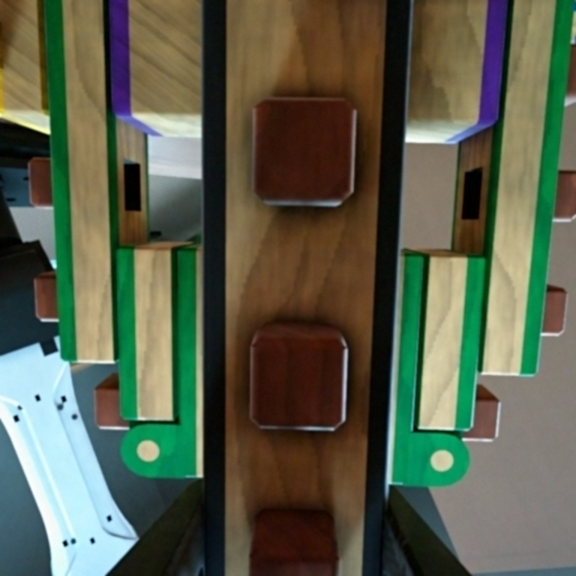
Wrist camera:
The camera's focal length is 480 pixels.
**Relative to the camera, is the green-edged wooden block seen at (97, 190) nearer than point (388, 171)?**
no

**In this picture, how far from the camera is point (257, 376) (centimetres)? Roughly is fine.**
7 centimetres

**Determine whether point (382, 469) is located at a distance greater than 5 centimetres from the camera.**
yes

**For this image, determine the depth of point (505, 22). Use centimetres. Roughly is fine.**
12 centimetres

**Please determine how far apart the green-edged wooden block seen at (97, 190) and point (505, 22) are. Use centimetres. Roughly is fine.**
11 centimetres

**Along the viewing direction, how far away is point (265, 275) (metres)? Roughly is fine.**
0.08 metres

